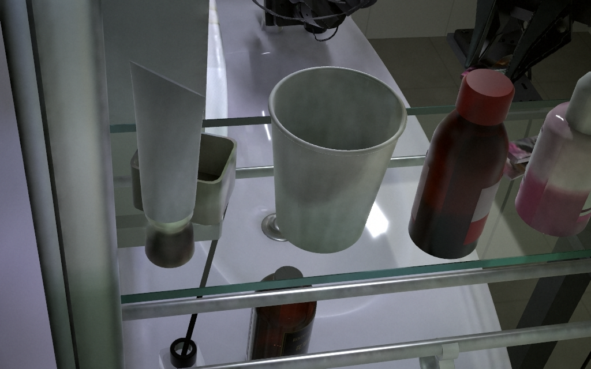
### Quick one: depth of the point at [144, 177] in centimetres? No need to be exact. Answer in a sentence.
That's 39 centimetres.

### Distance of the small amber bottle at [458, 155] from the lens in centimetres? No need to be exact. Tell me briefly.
About 40 centimetres.

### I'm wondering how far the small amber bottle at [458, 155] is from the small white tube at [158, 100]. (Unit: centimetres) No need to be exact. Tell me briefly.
Roughly 15 centimetres.

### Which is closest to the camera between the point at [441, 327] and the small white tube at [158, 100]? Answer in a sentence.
That's the small white tube at [158, 100].

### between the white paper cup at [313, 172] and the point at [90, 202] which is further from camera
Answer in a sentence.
The white paper cup at [313, 172], it's more distant.

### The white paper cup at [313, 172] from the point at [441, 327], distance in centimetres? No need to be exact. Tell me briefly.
Just about 69 centimetres.

